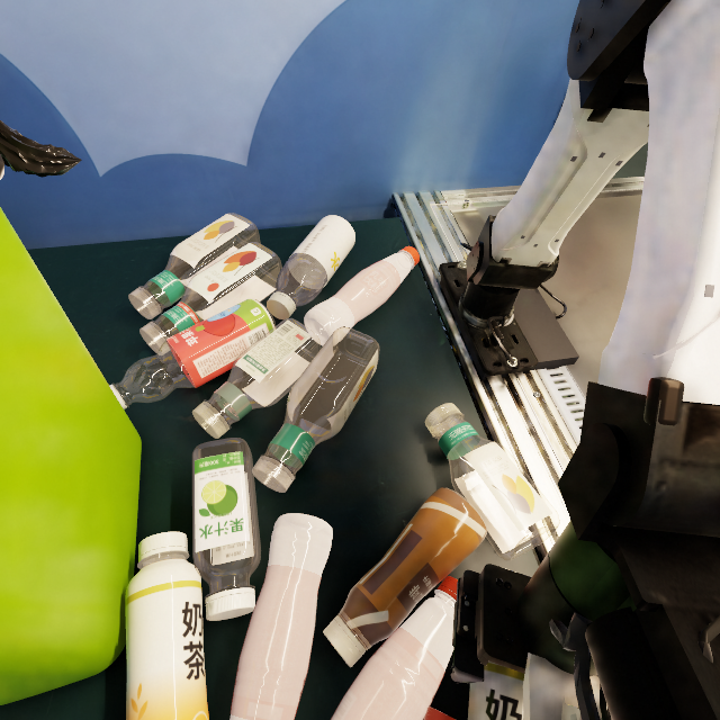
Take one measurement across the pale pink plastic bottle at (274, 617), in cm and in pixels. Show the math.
Physical span ≈ 5.1 cm
Opposite edges: (252, 614), (314, 625)
Span in the image = sqrt((314 - 252)^2 + (625 - 614)^2) = 63 px
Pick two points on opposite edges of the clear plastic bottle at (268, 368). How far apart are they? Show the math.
Physical span ≈ 14.0 cm
Opposite edges: (220, 413), (311, 329)
Span in the image = sqrt((311 - 220)^2 + (413 - 329)^2) = 124 px
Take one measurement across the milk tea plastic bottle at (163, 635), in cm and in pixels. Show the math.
Physical span ≈ 5.7 cm
Opposite edges: (126, 635), (203, 635)
Span in the image = 203 - 126 = 77 px
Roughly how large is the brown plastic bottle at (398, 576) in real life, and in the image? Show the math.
Physical span ≈ 14.6 cm
Opposite edges: (348, 627), (471, 504)
Span in the image = sqrt((471 - 348)^2 + (627 - 504)^2) = 174 px
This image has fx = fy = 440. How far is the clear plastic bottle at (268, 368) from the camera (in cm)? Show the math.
Distance from the camera = focal length * physical span / span in the image = 440 * 14.0 / 124 = 49.7 cm
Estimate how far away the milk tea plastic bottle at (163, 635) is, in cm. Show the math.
Distance from the camera = focal length * physical span / span in the image = 440 * 5.7 / 77 = 32.6 cm
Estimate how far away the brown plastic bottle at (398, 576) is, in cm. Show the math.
Distance from the camera = focal length * physical span / span in the image = 440 * 14.6 / 174 = 36.9 cm
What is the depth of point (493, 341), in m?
0.57
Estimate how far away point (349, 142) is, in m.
0.71
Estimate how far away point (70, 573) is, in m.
0.29
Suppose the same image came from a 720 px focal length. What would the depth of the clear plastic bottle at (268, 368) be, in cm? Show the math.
Distance from the camera = focal length * physical span / span in the image = 720 * 14.0 / 124 = 81.3 cm
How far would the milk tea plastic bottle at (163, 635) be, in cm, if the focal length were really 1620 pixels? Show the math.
Distance from the camera = focal length * physical span / span in the image = 1620 * 5.7 / 77 = 119.9 cm
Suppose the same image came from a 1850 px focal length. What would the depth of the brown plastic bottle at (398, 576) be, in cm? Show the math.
Distance from the camera = focal length * physical span / span in the image = 1850 * 14.6 / 174 = 155.2 cm
